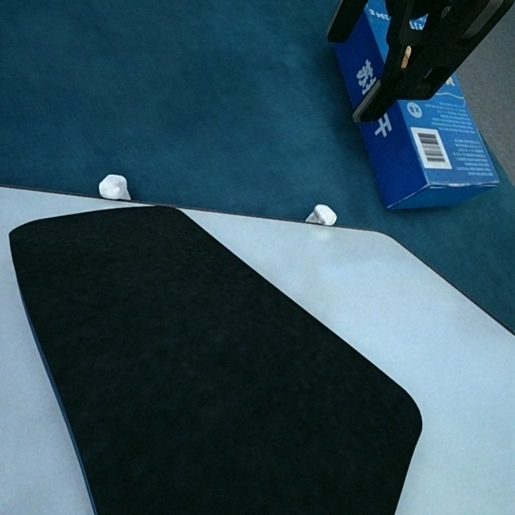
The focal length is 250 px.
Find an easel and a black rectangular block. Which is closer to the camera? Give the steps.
Easel: pixel (108, 186), depth ≈ 14.0 cm
Black rectangular block: pixel (195, 408), depth ≈ 4.2 cm
Depths: 4.2 < 14.0
Answer: black rectangular block
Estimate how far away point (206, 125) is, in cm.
21.5
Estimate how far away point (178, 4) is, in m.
0.24
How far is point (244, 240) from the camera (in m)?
0.14
